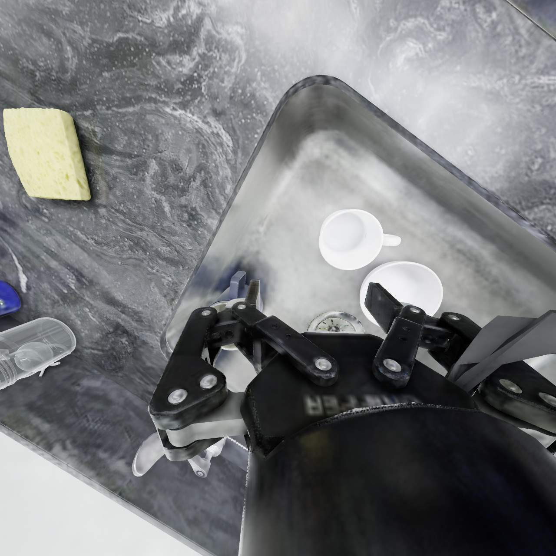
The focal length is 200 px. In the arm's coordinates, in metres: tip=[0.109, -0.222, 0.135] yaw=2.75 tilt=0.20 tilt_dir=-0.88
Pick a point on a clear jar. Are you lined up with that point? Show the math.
Clear jar: pixel (34, 344)
Where the gripper would land: (312, 246)
Gap right in the image ≈ -0.370 m
Gap up in the image ≈ -0.123 m
Image right, in the arm's axes = (cos(yaw), sin(yaw)) = (cos(2.75), sin(2.75)) = (-0.924, 0.382)
Image up, in the arm's axes = (-sin(yaw), cos(yaw)) = (-0.382, -0.924)
Move = gap right · image right + gap up · image up = -0.370 · (-0.924, 0.382) + (-0.123) · (-0.382, -0.924) = (0.389, -0.028) m
Target = tip + move = (0.109, -0.222) + (0.389, -0.028) = (0.498, -0.250) m
Length of the move = √(0.389² + (-0.028)²) = 0.390 m
Lined up (within 0.02 m)? 0.390 ≥ 0.02, so no
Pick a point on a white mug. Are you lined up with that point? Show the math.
White mug: pixel (363, 233)
Where the gripper would land: (312, 246)
Gap right in the image ≈ 0.082 m
Gap up in the image ≈ 0.027 m
Image right, in the arm's axes = (cos(yaw), sin(yaw)) = (cos(2.75), sin(2.75)) = (-0.924, 0.382)
Image up, in the arm's axes = (-sin(yaw), cos(yaw)) = (-0.382, -0.924)
Move = gap right · image right + gap up · image up = 0.082 · (-0.924, 0.382) + 0.027 · (-0.382, -0.924) = (-0.086, 0.006) m
Target = tip + move = (0.109, -0.222) + (-0.086, 0.006) = (0.023, -0.216) m
Length of the move = √((-0.086)² + 0.006²) = 0.086 m
Lined up (within 0.02 m)? 0.086 ≥ 0.02, so no
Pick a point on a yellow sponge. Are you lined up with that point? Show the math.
Yellow sponge: pixel (44, 149)
Where the gripper would land: (312, 246)
Gap right in the image ≈ -0.285 m
Gap up in the image ≈ 0.115 m
Image right, in the arm's axes = (cos(yaw), sin(yaw)) = (cos(2.75), sin(2.75)) = (-0.924, 0.382)
Image up, in the arm's axes = (-sin(yaw), cos(yaw)) = (-0.382, -0.924)
Move = gap right · image right + gap up · image up = -0.285 · (-0.924, 0.382) + 0.115 · (-0.382, -0.924) = (0.219, -0.215) m
Target = tip + move = (0.109, -0.222) + (0.219, -0.215) = (0.328, -0.437) m
Length of the move = √(0.219² + (-0.215)²) = 0.307 m
Lined up (within 0.02 m)? 0.307 ≥ 0.02, so no
